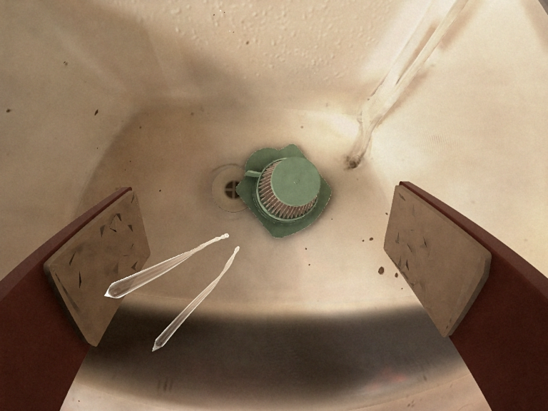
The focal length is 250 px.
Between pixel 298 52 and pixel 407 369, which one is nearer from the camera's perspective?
pixel 407 369

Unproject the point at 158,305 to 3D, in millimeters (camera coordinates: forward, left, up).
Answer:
(248, 130, -112)

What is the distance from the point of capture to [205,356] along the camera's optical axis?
17.6 centimetres

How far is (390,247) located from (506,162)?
14.2 centimetres

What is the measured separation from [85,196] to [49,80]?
0.539ft

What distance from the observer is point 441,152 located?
0.594ft

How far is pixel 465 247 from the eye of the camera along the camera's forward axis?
38mm

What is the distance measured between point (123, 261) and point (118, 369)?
6.27 inches

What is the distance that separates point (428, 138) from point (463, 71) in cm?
7.3

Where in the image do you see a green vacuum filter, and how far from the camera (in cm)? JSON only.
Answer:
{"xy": [284, 195], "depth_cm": 19.9}

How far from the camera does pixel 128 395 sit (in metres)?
0.118

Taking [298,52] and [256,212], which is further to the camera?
[256,212]

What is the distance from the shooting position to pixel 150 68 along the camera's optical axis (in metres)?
0.207

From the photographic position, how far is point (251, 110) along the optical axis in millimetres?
280

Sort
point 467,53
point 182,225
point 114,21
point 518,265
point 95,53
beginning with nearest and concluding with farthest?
point 518,265 < point 467,53 < point 114,21 < point 95,53 < point 182,225

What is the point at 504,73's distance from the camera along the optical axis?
9.5 cm

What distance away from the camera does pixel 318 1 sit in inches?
5.48

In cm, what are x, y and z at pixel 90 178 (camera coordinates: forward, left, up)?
(26.6, 23.8, 3.5)
